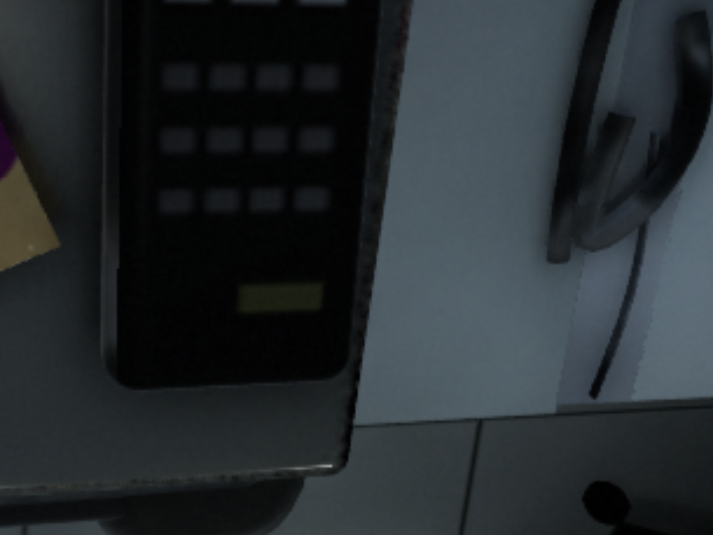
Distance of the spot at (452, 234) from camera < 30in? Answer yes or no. Yes.
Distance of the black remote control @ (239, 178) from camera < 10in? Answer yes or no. Yes.
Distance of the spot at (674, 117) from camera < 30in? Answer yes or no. Yes.
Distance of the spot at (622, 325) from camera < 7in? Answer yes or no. No.
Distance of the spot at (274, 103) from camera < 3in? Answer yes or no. No.
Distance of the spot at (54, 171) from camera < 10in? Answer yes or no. Yes.
